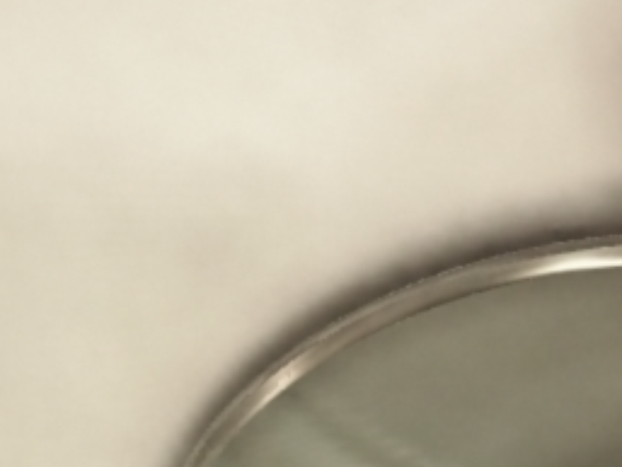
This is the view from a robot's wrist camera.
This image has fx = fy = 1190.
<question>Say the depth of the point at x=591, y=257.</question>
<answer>26.5 cm.</answer>
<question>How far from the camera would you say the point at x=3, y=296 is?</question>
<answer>28.5 cm.</answer>
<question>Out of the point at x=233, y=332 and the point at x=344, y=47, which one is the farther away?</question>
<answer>The point at x=233, y=332.</answer>
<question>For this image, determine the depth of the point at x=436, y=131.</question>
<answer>26.0 cm.</answer>
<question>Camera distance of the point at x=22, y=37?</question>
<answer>24.5 cm.</answer>
